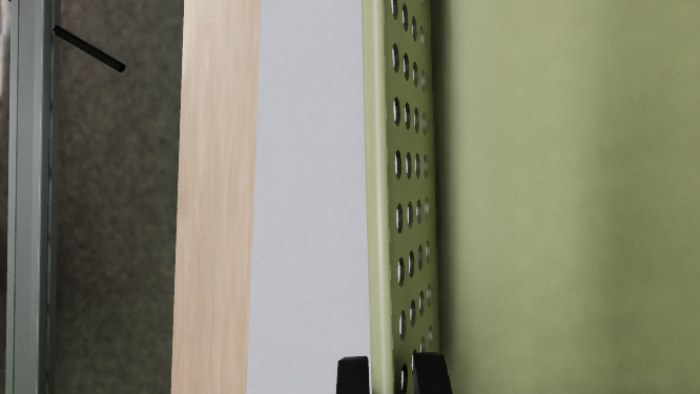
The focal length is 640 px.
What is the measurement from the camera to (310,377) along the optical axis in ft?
0.956

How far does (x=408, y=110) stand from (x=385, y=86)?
3.2 centimetres

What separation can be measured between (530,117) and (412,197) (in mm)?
65

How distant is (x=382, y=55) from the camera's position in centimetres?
16.1

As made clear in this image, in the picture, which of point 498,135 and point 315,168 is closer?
point 498,135

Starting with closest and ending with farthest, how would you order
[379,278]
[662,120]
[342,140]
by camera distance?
[379,278]
[662,120]
[342,140]

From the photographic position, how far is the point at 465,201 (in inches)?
9.30

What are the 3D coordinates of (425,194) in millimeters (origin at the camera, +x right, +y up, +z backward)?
(26, 1, -217)

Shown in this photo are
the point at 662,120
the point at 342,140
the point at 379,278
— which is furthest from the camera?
the point at 342,140

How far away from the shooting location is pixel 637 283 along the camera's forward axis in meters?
0.225

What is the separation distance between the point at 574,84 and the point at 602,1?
0.031 meters

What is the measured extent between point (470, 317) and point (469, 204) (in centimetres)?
4.2

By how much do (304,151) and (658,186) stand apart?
0.145m

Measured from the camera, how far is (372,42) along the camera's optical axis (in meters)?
0.162

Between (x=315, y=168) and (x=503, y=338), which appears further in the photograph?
(x=315, y=168)

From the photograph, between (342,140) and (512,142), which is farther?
(342,140)

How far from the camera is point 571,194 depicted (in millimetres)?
228

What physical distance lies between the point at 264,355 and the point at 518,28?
0.179 metres

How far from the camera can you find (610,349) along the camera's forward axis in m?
0.228

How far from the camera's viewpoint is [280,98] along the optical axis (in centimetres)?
28.7

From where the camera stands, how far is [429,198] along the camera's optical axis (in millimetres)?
225

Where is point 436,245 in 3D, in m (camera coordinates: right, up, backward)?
(0.032, -0.018, -0.238)

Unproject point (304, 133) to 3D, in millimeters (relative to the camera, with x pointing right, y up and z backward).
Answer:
(-20, 28, -286)
